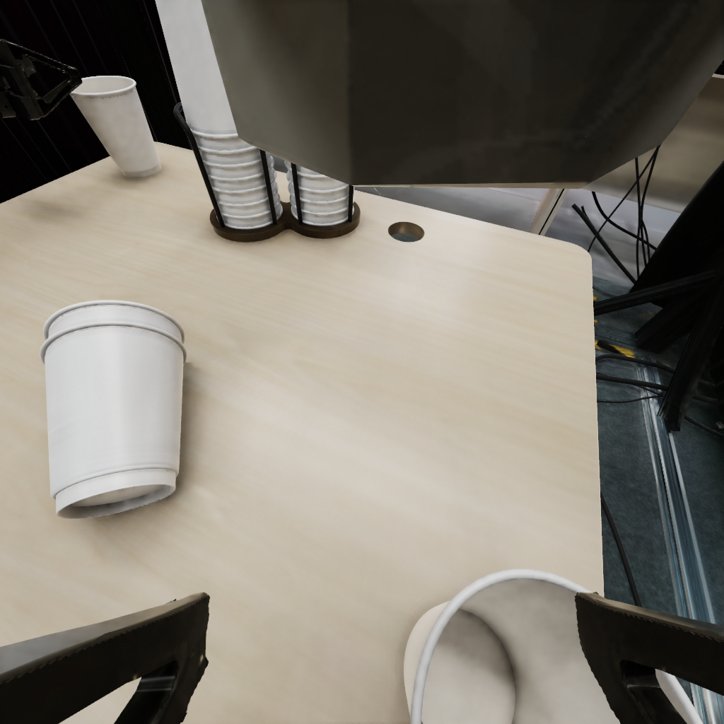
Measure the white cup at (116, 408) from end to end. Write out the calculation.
True size ≈ 13.2 cm
Edge pixels: (110, 321), (125, 511)
Apparent size = √((125 − 110)² + (511 − 321)²) = 191 px
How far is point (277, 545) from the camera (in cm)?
20.9
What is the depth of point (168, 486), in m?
0.22
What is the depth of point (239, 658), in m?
0.18
